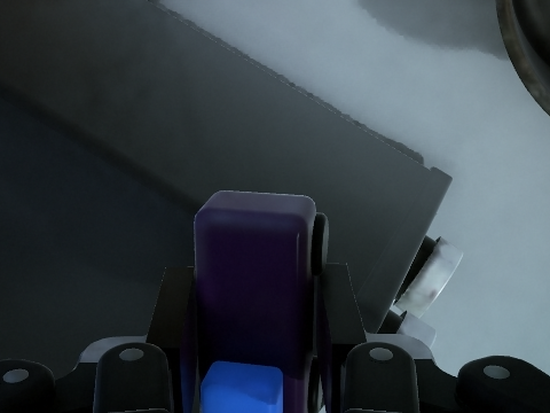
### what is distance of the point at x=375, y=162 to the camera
33.2cm.

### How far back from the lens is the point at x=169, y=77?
29.2cm.

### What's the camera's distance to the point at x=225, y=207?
15.2cm.

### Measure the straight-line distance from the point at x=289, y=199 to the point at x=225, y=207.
1.5cm.

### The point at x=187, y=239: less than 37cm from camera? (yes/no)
Yes.

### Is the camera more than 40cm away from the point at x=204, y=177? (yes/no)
No.

